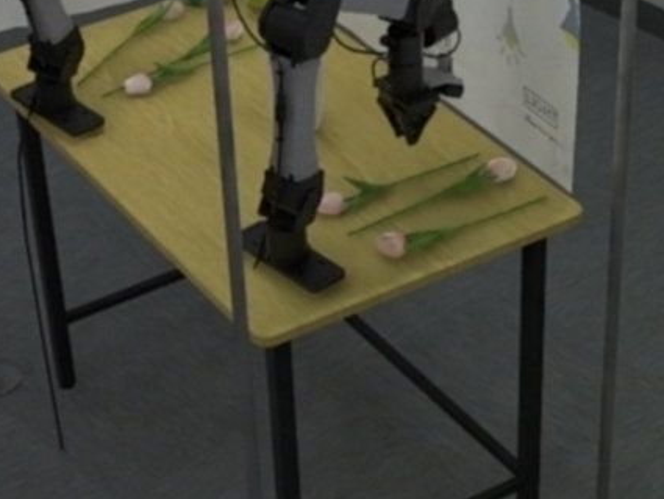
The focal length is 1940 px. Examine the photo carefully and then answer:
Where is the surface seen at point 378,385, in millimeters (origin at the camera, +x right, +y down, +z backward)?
(95, 274, -3909)

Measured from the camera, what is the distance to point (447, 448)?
3.74 m

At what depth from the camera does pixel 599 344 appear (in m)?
3.99

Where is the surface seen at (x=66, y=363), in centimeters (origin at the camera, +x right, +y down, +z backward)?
(-53.0, 22.8, -390.3)

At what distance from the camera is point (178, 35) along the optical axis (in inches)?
141.80

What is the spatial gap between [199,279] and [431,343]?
1.14 m

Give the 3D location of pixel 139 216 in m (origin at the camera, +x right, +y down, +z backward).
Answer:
(-0.306, -0.052, -3.108)

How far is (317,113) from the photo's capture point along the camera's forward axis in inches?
128.76

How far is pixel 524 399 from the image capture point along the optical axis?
3305 mm

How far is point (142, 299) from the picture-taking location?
418.3 centimetres

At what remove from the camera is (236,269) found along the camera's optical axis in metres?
2.67

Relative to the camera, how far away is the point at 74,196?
178.29 inches

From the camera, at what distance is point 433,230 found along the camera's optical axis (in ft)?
9.88
